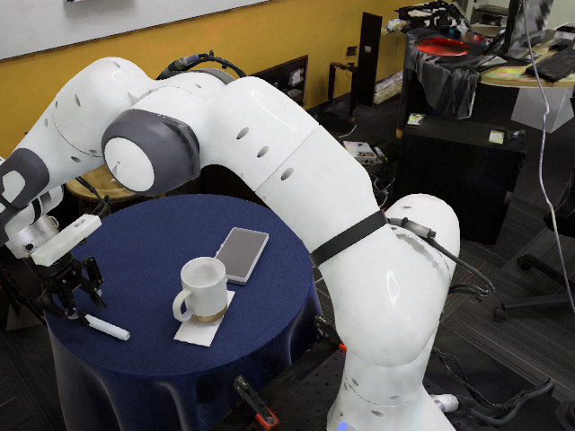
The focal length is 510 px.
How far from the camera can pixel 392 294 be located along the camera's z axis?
20.09 inches

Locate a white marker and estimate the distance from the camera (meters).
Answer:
[91,319], 1.031 meters

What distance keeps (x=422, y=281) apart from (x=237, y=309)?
0.616 m

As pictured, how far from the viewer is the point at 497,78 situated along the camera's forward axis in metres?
2.201

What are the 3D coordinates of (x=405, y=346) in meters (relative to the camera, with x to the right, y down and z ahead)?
(0.118, 0.130, 0.507)

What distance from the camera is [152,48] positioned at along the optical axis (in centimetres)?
239.5

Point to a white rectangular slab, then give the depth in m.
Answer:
(190, 332), 1.020 m

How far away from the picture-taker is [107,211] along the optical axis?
172.3 cm

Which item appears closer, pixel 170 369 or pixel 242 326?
pixel 170 369

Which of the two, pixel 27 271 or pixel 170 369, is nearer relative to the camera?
pixel 170 369

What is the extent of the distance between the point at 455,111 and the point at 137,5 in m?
1.493

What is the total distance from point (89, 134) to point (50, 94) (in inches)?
68.54

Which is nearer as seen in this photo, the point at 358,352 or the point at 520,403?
the point at 358,352

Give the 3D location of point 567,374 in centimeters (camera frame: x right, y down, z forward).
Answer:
(101.0, 57.6, 183.9)

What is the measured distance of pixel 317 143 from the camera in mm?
551

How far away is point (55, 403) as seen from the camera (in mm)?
1715

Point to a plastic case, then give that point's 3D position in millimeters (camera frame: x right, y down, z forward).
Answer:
(249, 251), at (-90, 85, 1194)

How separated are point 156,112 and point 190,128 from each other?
4.2 centimetres

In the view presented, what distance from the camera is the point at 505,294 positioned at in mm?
2161

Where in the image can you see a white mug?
(205,284)

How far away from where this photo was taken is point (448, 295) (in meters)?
2.152
